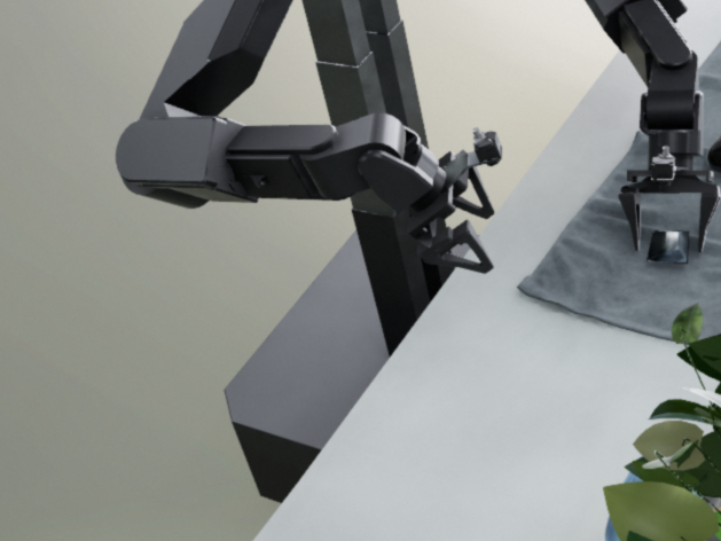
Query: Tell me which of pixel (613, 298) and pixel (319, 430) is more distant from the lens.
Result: Pixel (319, 430).
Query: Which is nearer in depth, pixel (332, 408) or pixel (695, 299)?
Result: Pixel (695, 299).
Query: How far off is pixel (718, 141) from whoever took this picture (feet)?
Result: 5.5 feet.
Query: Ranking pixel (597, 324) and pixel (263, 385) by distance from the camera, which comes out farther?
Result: Pixel (263, 385).
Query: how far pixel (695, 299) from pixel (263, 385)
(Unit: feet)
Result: 3.2 feet.
